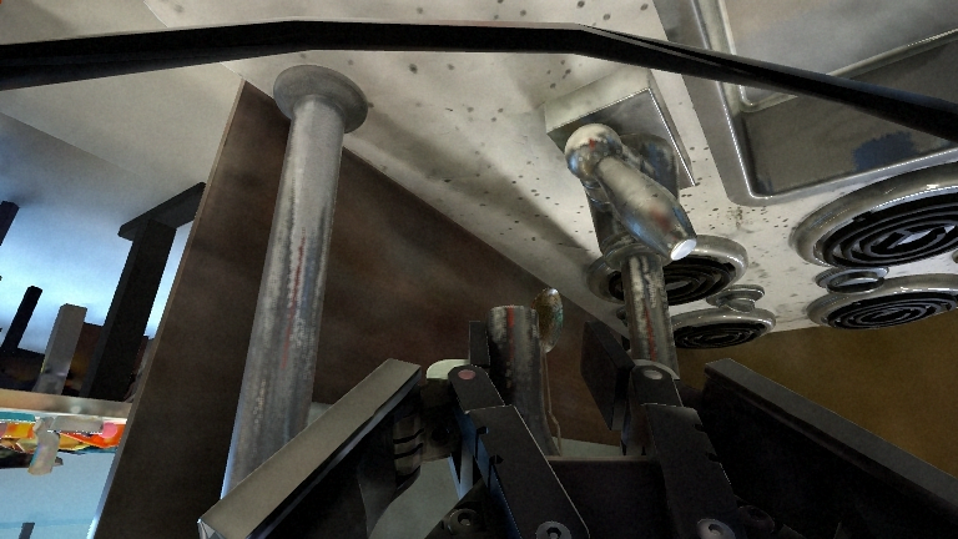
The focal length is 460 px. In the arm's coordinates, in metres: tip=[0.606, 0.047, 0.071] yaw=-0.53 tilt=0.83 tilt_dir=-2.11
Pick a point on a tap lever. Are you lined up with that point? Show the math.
Tap lever: at (600, 179)
Spot straight below the gripper: (523, 85)
Gap right in the image ≈ 0.029 m
Gap up in the image ≈ 0.010 m (measured in the arm's xy plane; from this camera angle, the point appears below the landing spot)
Image right, in the arm's axes = (cos(yaw), sin(yaw)) = (cos(-0.53), sin(-0.53)) = (0.863, -0.506)
Image up, in the arm's axes = (-sin(yaw), cos(yaw)) = (0.506, 0.863)
Move = gap right × image right + gap up × image up = 0.029 × (0.863, -0.506) + 0.010 × (0.506, 0.863) = (0.030, -0.006) m
Goal = tip + move = (0.606, 0.047) + (0.030, -0.006) = (0.636, 0.041) m
Length of the move = √(0.030² + (-0.006)²) = 0.031 m
Lined up (within 0.02 m)? 0.031 ≥ 0.02, so no
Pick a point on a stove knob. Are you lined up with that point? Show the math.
Stove knob: at (840, 287)
Spot straight below the gripper: (523, 85)
Gap right in the image ≈ 0.315 m
Gap up in the image ≈ -0.206 m
Image right, in the arm's axes = (cos(yaw), sin(yaw)) = (cos(-0.53), sin(-0.53)) = (0.863, -0.506)
Image up, in the arm's axes = (-sin(yaw), cos(yaw)) = (0.506, 0.863)
Move = gap right × image right + gap up × image up = 0.315 × (0.863, -0.506) + (-0.206) × (0.506, 0.863) = (0.168, -0.337) m
Goal = tip + move = (0.606, 0.047) + (0.168, -0.337) = (0.774, -0.290) m
Length of the move = √(0.168² + (-0.337)²) = 0.377 m
Lined up (within 0.02 m)? 0.377 ≥ 0.02, so no
